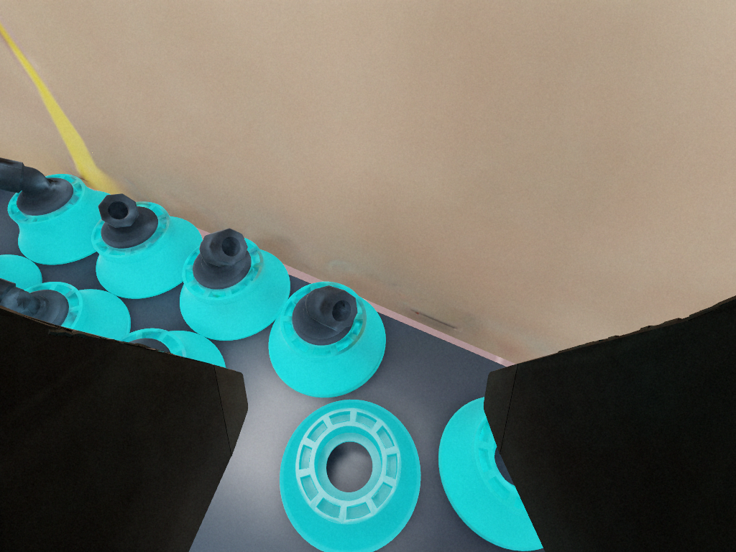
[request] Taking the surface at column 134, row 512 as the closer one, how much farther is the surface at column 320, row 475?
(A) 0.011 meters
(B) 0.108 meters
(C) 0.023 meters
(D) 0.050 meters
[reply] (B) 0.108 meters
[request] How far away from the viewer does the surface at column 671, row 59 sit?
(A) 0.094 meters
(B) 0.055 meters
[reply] (A) 0.094 meters
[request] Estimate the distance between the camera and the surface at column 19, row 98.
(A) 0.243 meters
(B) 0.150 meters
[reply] (A) 0.243 meters
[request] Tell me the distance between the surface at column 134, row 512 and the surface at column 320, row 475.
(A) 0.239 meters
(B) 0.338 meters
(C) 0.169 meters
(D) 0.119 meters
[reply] (D) 0.119 meters
